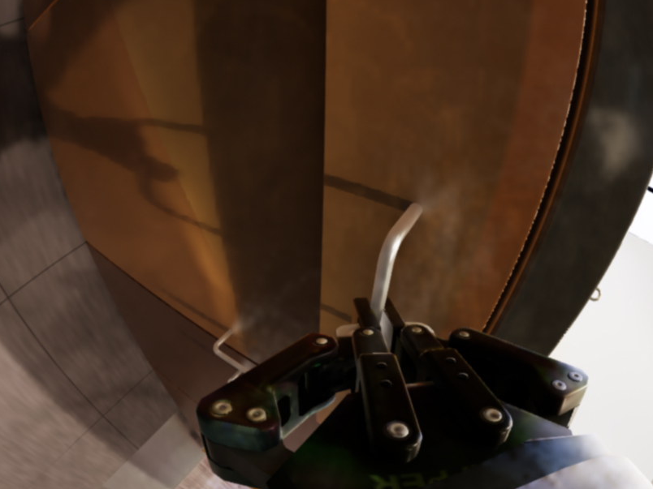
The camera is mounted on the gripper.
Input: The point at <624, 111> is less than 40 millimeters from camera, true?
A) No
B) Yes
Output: A
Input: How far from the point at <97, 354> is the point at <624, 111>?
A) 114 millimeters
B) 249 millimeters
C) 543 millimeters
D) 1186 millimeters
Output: D
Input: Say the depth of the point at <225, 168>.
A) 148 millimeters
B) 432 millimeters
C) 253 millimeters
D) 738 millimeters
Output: C
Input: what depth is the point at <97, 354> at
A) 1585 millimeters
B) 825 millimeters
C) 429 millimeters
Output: B
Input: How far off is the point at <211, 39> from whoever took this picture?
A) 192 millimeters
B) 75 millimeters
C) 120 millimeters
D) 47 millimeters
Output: A
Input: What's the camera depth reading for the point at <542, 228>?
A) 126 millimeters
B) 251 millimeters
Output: A
